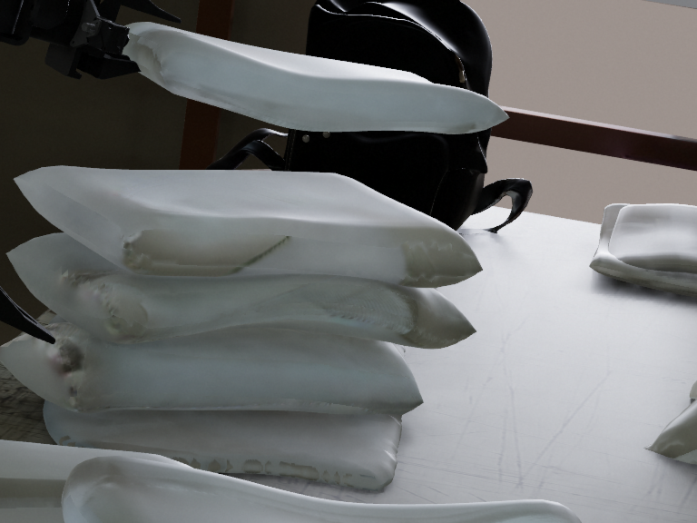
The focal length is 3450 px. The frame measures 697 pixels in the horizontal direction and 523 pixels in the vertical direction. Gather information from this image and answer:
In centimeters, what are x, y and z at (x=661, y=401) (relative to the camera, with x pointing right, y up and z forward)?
(29.2, -13.1, 322.8)

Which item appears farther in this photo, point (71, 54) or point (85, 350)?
point (71, 54)

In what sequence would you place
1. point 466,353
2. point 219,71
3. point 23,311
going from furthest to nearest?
point 466,353 → point 219,71 → point 23,311

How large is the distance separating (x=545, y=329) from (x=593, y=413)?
27.8 centimetres

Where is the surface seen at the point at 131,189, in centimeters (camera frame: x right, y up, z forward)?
(-18.6, 6.2, 294.7)

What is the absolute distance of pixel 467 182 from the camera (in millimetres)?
3701

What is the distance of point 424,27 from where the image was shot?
12.102ft

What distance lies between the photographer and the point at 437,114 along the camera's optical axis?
125.64 inches

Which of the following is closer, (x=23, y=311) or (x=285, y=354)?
(x=23, y=311)

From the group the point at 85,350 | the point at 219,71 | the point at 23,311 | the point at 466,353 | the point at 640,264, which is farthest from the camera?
the point at 640,264

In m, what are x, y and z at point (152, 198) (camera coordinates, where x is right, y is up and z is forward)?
(-0.167, 0.054, 2.930)

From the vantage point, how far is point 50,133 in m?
4.777

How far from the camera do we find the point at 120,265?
284.9cm

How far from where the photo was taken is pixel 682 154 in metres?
4.572

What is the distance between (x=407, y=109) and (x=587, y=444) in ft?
1.178

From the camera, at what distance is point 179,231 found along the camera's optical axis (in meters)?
2.839

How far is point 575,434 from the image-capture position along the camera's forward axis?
3.088 metres

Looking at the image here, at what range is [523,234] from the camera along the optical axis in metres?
3.803

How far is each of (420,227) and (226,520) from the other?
768 millimetres

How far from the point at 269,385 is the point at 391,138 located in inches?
29.44

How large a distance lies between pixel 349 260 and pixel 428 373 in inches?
12.72

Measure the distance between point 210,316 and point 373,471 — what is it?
187 mm

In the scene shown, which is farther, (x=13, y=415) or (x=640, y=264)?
(x=640, y=264)
